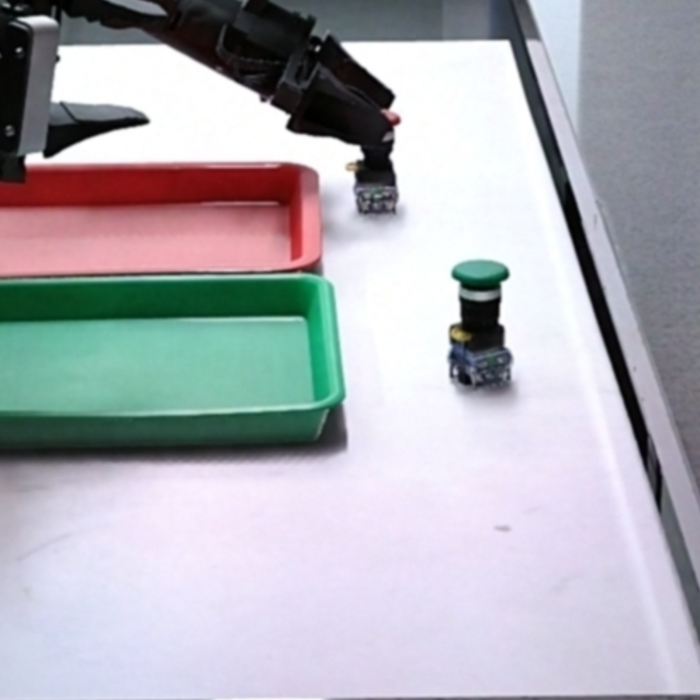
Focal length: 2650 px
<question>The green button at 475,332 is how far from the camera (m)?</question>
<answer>1.70</answer>
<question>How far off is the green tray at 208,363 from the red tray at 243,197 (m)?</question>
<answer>0.33</answer>
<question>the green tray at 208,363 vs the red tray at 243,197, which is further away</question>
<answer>red tray</answer>
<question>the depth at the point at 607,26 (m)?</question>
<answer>2.20</answer>
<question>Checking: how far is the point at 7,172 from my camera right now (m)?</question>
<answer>1.61</answer>
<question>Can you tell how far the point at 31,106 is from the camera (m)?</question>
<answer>1.51</answer>
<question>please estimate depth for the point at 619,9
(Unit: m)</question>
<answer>2.25</answer>
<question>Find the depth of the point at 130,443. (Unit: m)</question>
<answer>1.63</answer>
